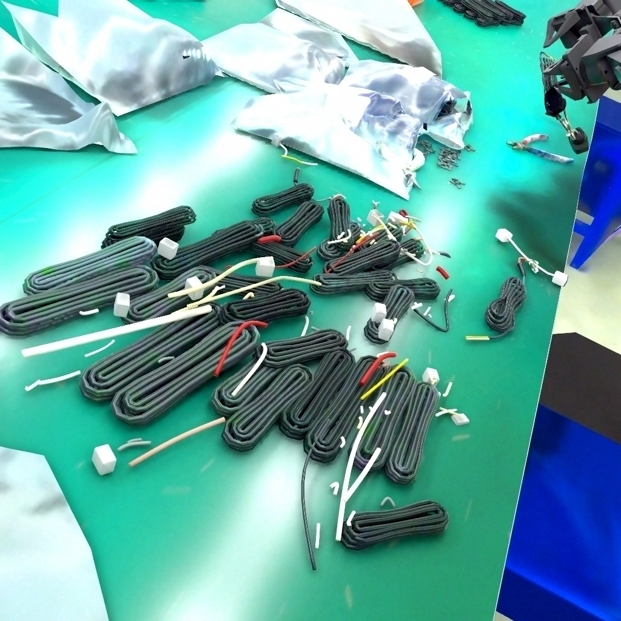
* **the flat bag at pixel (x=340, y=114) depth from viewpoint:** 49 in
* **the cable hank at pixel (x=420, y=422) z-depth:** 31 in
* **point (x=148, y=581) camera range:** 23 in
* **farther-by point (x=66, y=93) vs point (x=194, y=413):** 15 in
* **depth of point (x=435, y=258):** 43 in
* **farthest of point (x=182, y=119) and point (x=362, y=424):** point (x=182, y=119)
